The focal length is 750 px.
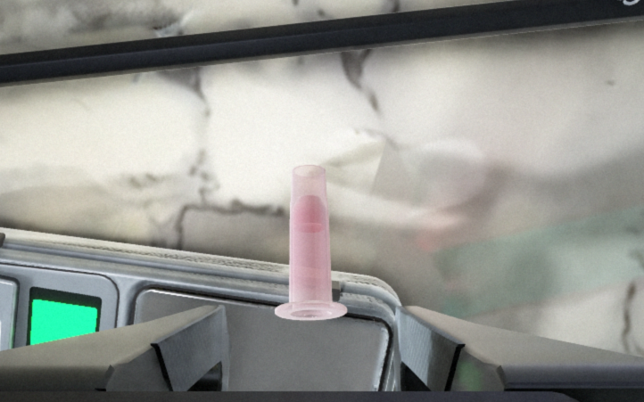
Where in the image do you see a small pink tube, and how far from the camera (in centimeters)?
(310, 199), 16.4 centimeters

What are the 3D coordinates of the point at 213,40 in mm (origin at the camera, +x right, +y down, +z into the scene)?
(-23, -34, 159)

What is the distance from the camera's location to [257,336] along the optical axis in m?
0.168

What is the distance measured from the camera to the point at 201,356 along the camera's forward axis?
12.2cm

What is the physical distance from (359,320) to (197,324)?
56 mm

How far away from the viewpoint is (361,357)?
0.170m

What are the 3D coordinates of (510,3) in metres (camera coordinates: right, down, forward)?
(0.040, -0.042, 0.159)

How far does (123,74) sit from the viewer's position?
0.534 ft

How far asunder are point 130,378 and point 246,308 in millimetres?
80

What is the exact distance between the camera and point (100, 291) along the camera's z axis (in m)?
0.165

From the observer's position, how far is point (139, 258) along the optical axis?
0.550 ft

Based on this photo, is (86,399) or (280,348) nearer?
(86,399)

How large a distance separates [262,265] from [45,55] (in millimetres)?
66

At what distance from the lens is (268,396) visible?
0.249ft

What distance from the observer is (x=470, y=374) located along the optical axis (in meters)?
0.092

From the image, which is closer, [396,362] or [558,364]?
[558,364]

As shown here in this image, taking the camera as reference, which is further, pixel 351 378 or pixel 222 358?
pixel 351 378

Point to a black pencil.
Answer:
[538, 13]

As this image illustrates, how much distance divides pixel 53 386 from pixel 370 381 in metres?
0.104
